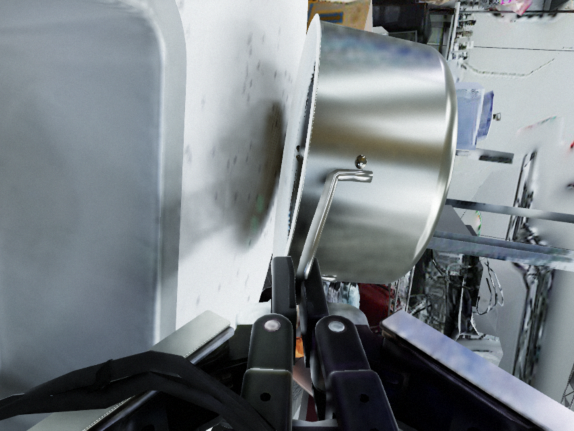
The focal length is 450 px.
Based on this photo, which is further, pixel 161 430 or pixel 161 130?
pixel 161 130

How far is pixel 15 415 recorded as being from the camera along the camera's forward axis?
0.075 meters

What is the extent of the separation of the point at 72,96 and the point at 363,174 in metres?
0.105

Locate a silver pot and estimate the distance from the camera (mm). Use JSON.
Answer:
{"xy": [346, 151], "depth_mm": 168}

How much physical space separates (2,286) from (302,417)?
54.79 inches

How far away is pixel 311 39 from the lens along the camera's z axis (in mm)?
236

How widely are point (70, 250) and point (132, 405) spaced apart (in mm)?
79

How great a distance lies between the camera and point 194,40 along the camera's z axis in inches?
6.32

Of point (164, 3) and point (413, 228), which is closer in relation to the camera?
point (164, 3)

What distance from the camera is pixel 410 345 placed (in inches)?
4.78

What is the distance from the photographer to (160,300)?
16.1cm

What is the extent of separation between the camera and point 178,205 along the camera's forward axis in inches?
6.42

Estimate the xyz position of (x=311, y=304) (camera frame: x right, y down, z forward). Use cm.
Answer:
(0.8, 2.8, 14.4)

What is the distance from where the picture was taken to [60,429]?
9.2 cm

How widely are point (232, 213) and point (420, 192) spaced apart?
9.1 centimetres

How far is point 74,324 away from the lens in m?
0.168

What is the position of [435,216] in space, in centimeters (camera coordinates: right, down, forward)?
(5.8, 0.0, 17.9)

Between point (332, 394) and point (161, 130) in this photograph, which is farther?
point (161, 130)
